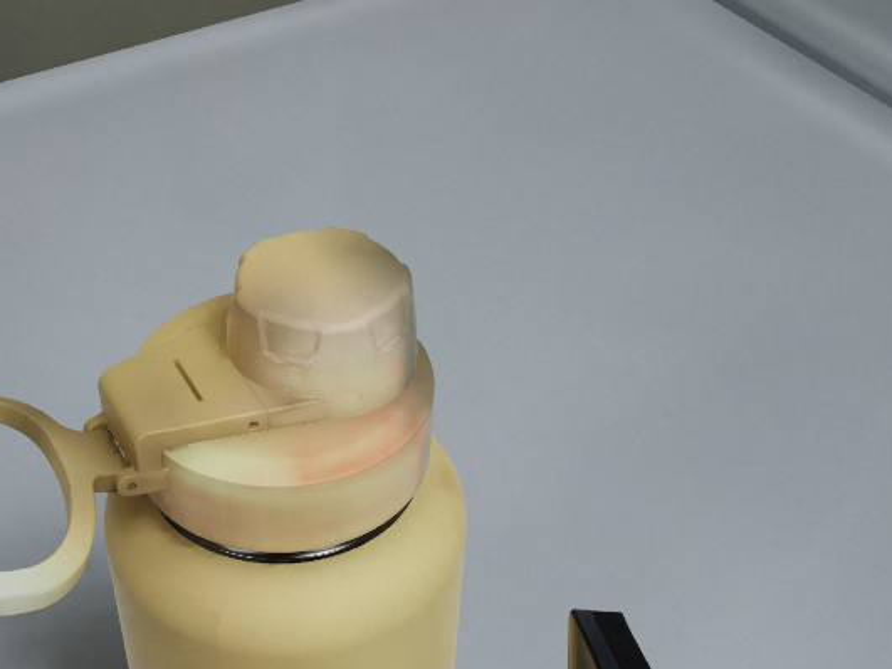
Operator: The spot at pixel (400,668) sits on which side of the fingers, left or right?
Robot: right
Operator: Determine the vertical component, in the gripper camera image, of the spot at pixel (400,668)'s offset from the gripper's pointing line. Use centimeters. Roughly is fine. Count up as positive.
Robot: -6
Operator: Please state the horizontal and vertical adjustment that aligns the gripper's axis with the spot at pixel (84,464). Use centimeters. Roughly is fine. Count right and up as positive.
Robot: (-4, 0)
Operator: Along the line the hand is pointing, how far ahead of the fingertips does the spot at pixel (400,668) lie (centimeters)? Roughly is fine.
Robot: 11
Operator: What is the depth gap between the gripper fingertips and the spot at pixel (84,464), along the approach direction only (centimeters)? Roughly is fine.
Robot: 9
